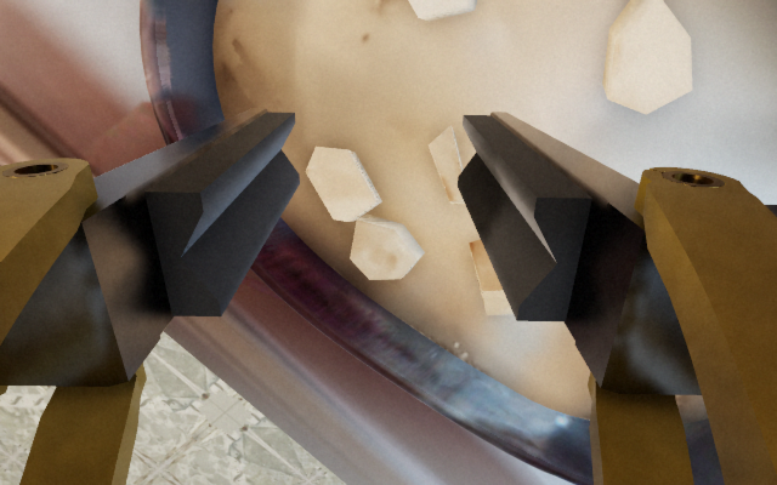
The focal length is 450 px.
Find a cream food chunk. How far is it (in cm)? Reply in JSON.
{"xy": [358, 194], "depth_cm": 21.7}
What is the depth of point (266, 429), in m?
1.42
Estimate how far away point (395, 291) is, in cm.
24.8
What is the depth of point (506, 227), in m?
0.09
